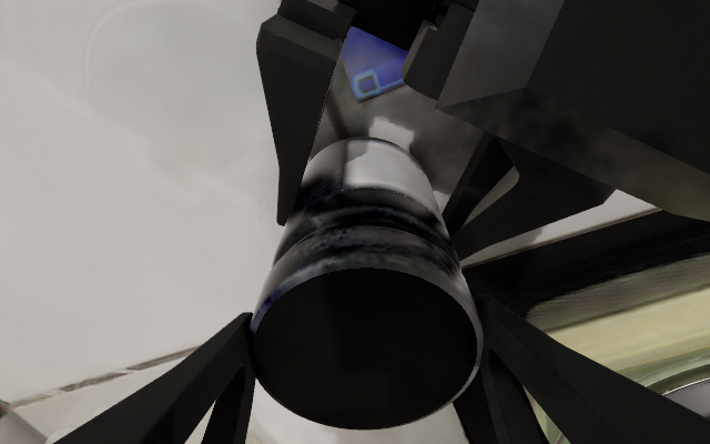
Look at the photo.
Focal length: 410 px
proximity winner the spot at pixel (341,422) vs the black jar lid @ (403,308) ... The black jar lid @ (403,308)
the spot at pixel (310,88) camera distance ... 10 centimeters
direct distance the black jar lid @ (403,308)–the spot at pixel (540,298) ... 13 centimeters
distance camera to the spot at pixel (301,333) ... 11 centimeters
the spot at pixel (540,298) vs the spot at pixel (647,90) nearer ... The spot at pixel (647,90)
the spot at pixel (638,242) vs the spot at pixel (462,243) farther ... The spot at pixel (638,242)
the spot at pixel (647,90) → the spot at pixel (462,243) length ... 12 centimeters
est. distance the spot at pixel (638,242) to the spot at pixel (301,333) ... 19 centimeters
